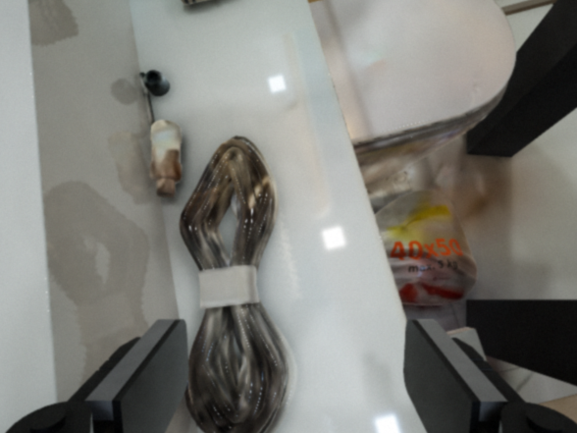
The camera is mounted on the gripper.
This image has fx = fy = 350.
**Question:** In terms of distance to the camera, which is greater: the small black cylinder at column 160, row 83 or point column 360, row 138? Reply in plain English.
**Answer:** Point column 360, row 138 lies farther out.

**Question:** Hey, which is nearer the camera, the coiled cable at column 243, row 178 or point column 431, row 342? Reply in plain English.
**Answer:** That would be point column 431, row 342.

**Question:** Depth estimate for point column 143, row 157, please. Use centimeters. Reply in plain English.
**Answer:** Depth: 22.0 cm.

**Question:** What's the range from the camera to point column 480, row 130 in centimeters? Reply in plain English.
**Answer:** 105.3 cm, roughly.

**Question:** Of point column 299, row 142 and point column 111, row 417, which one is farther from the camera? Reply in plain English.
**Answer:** That would be point column 299, row 142.

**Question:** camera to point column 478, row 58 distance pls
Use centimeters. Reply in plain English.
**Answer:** Around 74.1 cm.

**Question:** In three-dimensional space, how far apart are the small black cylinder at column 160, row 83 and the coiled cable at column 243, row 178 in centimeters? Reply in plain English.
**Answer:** It comes to 9.5 cm.

